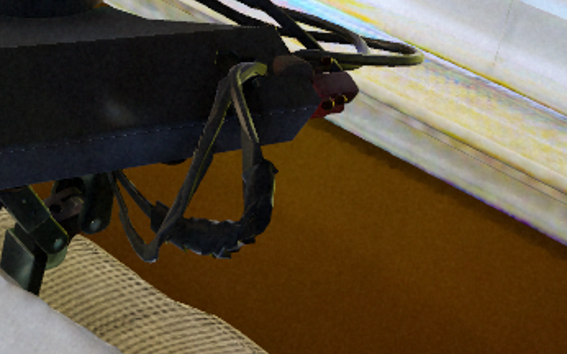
**Question:** What is the distance between the camera and the surface at 40,110? Answer in a sentence.
**Answer:** I'd say 14.4 inches.

**Question:** What is the distance between the camera and the surface at 72,341? Answer in a sentence.
**Answer:** I'd say 17.9 inches.

**Question:** What is the distance between the camera and the surface at 277,90? Answer in a sentence.
**Answer:** I'd say 16.8 inches.

**Question:** What is the distance between the camera and the surface at 182,269? Answer in a sentence.
**Answer:** I'd say 47.9 inches.

**Question:** What is the distance between the camera and the surface at 22,100? Answer in a sentence.
**Answer:** I'd say 14.4 inches.

**Question:** What is the distance between the camera and the surface at 235,313? Answer in a sentence.
**Answer:** I'd say 46.4 inches.

